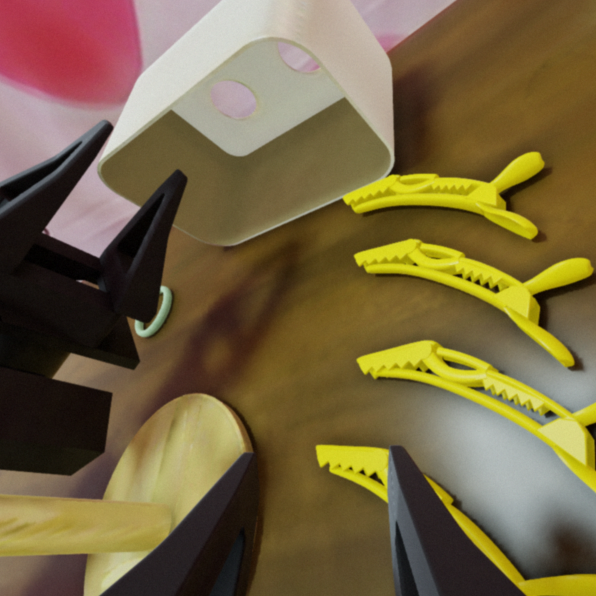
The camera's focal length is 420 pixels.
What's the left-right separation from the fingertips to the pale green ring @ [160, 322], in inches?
left: 5.5 in

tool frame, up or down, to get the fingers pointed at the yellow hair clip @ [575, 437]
down

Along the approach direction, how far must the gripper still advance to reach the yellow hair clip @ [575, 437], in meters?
about 0.023 m

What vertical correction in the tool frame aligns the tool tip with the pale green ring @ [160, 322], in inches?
down: 3.2 in

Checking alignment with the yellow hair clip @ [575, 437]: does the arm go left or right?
right

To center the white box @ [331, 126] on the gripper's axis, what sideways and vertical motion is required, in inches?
left: 0.2 in, up: 2.5 in

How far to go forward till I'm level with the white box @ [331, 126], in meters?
about 0.248 m

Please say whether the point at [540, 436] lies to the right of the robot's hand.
yep

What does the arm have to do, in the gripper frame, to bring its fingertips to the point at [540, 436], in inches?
right: 2.7 in, down: 0.7 in, forward: 1.1 in

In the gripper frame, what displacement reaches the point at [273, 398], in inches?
left: 1.3 in, down: 2.7 in, forward: 4.3 in

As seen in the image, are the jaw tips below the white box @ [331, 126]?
yep

